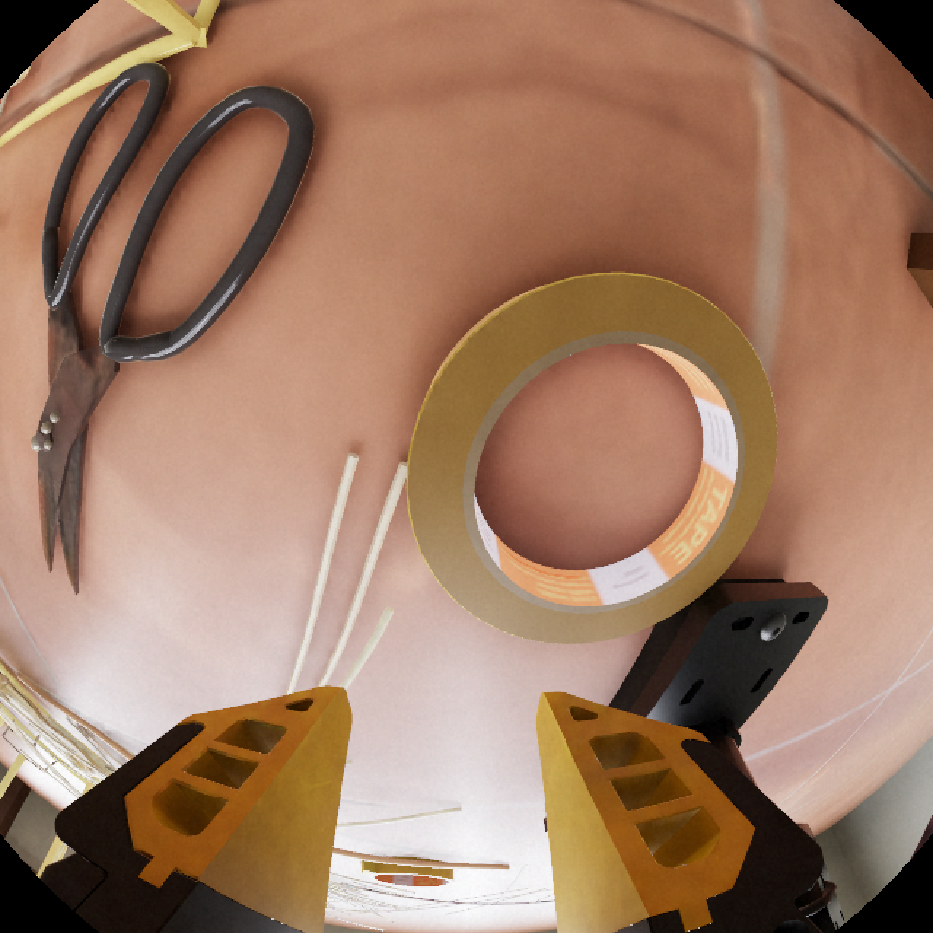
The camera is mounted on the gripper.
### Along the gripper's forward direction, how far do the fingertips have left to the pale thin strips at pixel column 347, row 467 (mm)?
45

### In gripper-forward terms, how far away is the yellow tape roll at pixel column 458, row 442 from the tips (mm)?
30

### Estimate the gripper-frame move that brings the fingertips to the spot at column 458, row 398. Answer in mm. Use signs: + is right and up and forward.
(4, 65, 29)

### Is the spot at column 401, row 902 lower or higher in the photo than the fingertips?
lower

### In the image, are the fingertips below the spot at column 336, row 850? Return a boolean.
false

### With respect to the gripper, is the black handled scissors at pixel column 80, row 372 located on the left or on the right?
left

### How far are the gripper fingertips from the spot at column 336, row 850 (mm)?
295

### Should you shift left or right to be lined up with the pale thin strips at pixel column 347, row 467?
left

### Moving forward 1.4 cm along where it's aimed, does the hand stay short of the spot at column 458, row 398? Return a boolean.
true

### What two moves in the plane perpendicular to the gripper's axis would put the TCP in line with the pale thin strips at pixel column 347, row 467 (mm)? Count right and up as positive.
(-27, 43)

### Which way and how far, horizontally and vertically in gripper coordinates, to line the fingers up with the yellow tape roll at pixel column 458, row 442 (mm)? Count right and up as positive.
(4, 55)

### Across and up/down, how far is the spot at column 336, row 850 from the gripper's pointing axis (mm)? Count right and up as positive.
(-97, -276)

